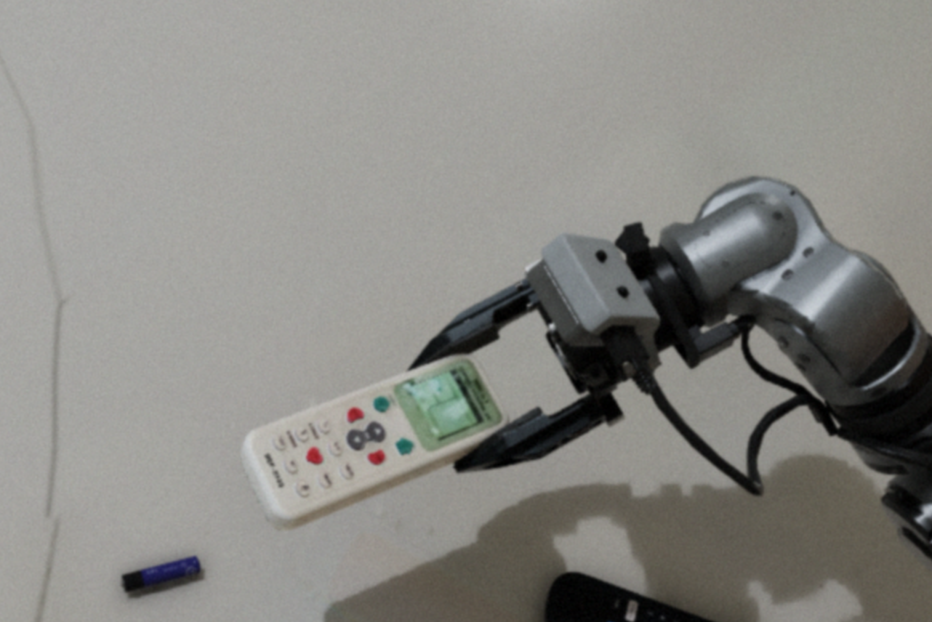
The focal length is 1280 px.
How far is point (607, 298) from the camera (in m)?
0.564
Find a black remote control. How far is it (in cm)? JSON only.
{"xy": [585, 619], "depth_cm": 74.3}
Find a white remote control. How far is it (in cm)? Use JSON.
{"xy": [281, 462], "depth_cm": 60.5}
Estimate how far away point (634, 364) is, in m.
0.568
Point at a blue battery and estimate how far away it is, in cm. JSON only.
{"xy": [144, 579], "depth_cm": 70.3}
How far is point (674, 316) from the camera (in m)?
0.623
